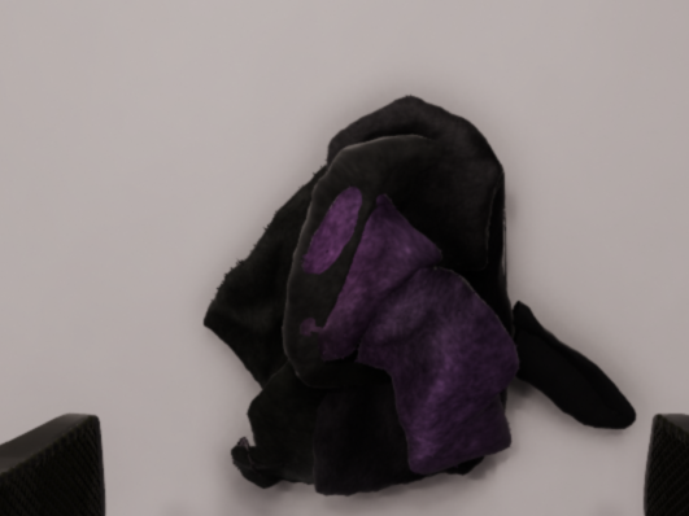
measured distance the spot at pixel <33, 455> to the spot at pixel <457, 349> (mm): 96
the spot at pixel <457, 349>/the spot at pixel <33, 455> closer to camera: spot at pixel <33, 455>
the spot at pixel <478, 83> depth (mm): 252
the spot at pixel <557, 81> depth (mm): 251
